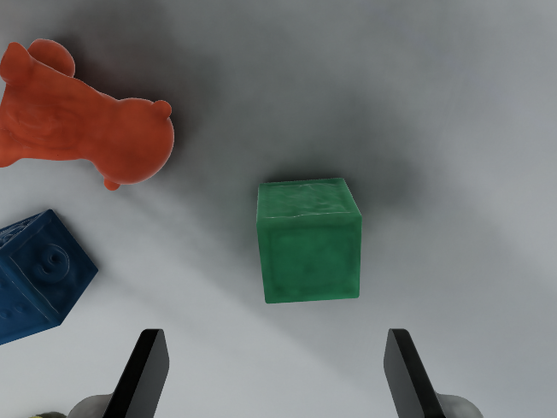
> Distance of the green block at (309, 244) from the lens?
19.1 cm
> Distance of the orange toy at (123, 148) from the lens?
18.4 cm
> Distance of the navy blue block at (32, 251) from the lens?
21.6 cm
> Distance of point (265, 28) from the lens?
19.5 cm
